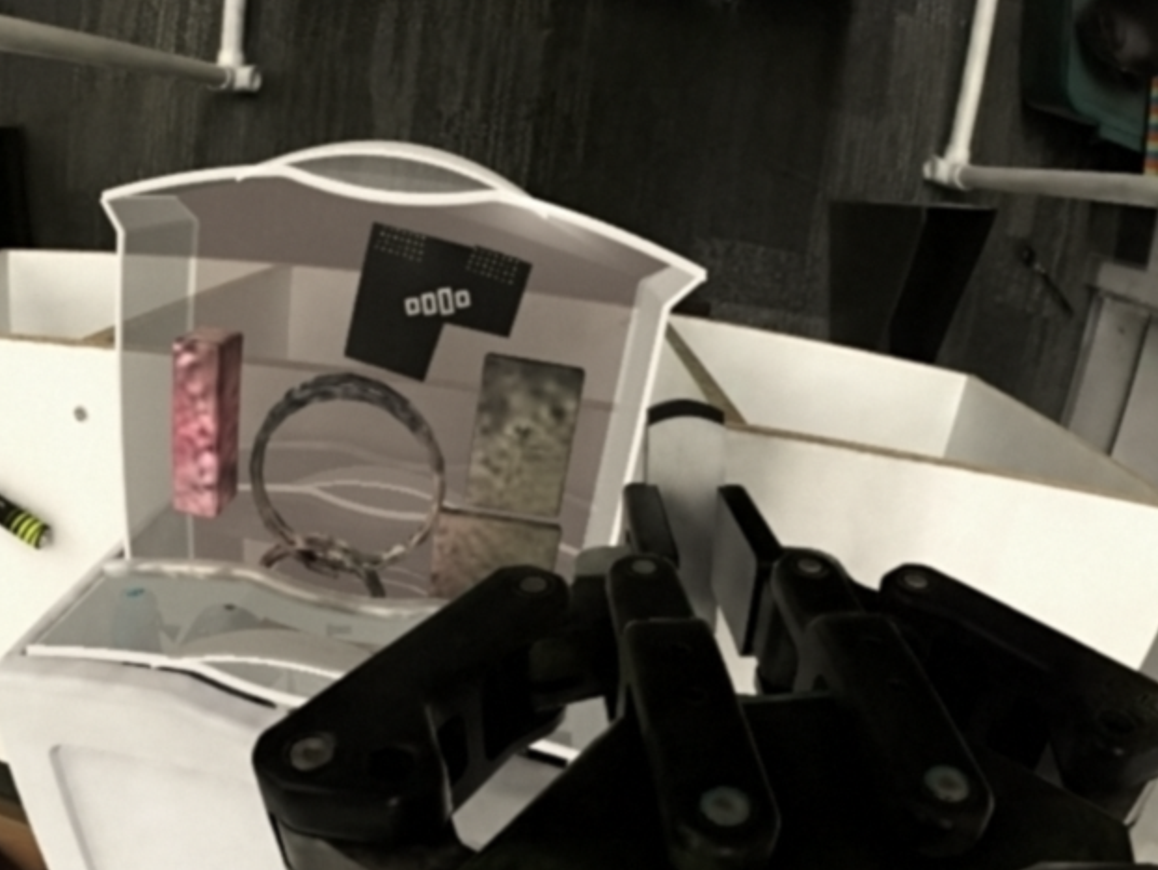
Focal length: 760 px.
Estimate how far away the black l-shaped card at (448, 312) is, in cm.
22.1
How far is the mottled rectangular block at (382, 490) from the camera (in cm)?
25.9
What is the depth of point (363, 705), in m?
0.090
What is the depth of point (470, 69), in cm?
98.8
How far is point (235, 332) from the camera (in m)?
0.230
